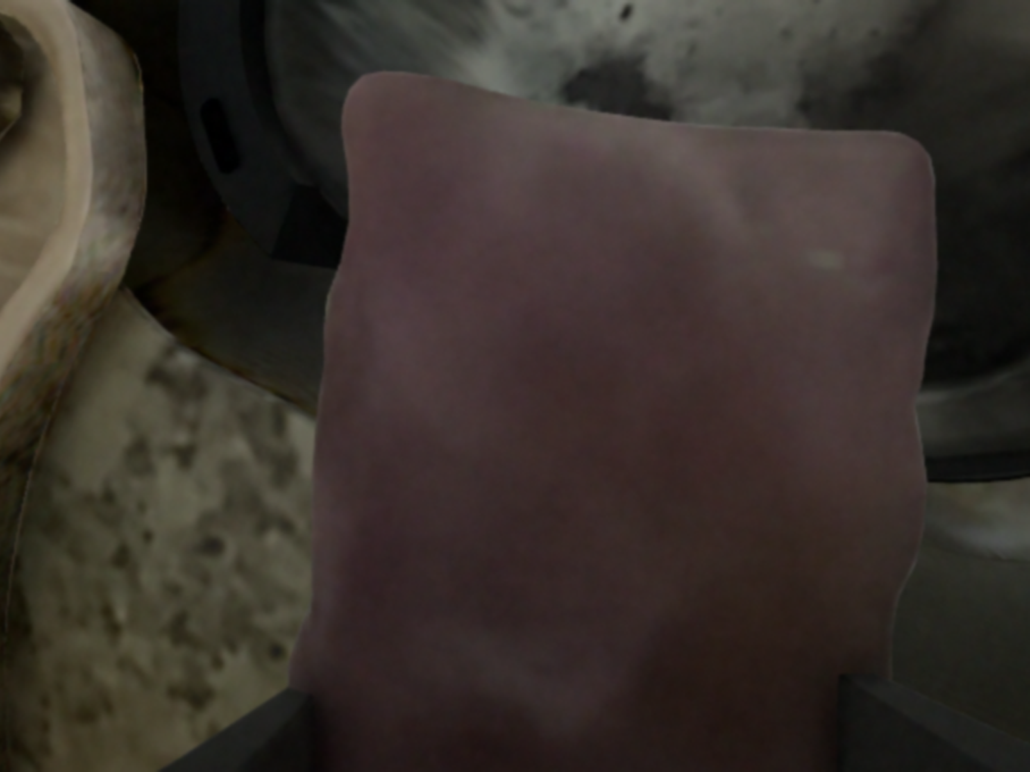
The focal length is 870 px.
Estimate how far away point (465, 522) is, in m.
0.09
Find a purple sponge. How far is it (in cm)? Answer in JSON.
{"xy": [555, 383], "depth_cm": 9.0}
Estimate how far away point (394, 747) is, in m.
0.10
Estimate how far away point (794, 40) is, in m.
0.28
